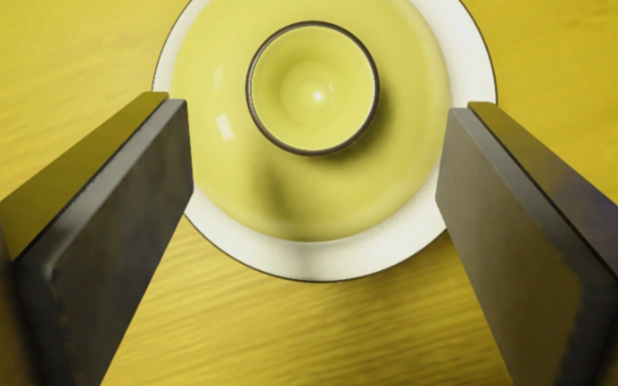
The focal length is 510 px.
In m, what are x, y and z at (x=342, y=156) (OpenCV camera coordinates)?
(0.008, -0.009, 0.123)

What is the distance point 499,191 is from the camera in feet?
0.197

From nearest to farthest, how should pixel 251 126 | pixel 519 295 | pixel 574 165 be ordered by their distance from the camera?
pixel 519 295 < pixel 251 126 < pixel 574 165

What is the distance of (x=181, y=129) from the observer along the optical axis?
0.081 metres

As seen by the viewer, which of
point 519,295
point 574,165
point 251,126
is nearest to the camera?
point 519,295

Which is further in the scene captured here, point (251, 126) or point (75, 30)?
point (75, 30)

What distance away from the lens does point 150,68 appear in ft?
0.655

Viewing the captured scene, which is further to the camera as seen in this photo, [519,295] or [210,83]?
[210,83]

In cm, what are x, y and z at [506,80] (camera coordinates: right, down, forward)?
(7.2, -4.1, 18.8)

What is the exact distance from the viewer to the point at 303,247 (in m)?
0.139

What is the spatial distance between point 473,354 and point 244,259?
10.3 cm

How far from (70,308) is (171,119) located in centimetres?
3.7

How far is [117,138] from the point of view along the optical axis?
0.214 ft

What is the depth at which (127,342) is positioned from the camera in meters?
0.200

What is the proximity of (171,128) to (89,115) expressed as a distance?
0.145 metres

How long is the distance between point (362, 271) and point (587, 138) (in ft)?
0.358

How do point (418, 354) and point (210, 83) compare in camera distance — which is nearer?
point (210, 83)

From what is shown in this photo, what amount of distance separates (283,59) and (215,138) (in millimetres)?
29

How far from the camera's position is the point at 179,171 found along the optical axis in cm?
8.1

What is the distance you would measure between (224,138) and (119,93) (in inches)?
3.80

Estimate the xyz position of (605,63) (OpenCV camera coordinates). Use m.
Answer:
(0.106, -0.046, 0.185)

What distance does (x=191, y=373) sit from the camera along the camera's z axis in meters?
0.197

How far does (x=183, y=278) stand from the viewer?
7.79 inches
